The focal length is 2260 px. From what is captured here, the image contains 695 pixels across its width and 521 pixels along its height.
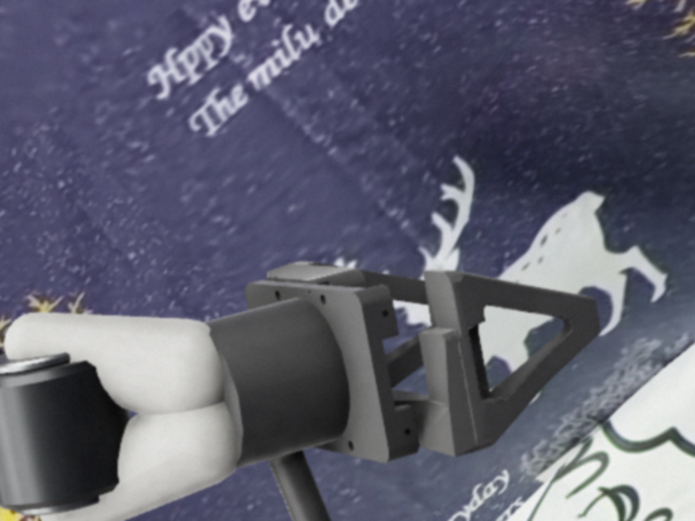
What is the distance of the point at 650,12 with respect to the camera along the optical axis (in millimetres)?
1260

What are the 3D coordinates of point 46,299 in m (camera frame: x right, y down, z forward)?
(-0.162, 0.021, 1.216)

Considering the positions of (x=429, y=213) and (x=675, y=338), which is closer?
(x=429, y=213)

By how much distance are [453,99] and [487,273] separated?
13.0 centimetres

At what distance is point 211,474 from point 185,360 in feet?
0.15

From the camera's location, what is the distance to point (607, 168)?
1.37 m

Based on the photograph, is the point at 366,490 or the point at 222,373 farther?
the point at 366,490

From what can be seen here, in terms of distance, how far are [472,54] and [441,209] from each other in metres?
0.10

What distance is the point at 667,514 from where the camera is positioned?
149.1cm

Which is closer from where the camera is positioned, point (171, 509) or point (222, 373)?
point (222, 373)

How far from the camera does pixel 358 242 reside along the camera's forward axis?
127.9 centimetres

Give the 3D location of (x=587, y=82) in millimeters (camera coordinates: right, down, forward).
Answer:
(138, -103, 1299)

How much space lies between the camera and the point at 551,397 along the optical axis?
1.47 meters

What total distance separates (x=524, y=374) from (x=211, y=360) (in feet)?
0.39

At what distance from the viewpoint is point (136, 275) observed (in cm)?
123.3

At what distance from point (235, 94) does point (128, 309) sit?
0.484 feet

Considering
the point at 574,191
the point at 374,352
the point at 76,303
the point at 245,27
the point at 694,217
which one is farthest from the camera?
the point at 694,217

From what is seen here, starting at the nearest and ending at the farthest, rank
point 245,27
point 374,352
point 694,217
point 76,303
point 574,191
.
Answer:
1. point 374,352
2. point 245,27
3. point 76,303
4. point 574,191
5. point 694,217

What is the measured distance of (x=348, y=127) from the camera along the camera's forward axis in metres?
1.22

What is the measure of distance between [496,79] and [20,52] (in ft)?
0.95

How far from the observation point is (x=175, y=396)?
829mm

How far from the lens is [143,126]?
1166 mm

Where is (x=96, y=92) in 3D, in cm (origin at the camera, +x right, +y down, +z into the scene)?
(-12.6, -8.4, 114.0)
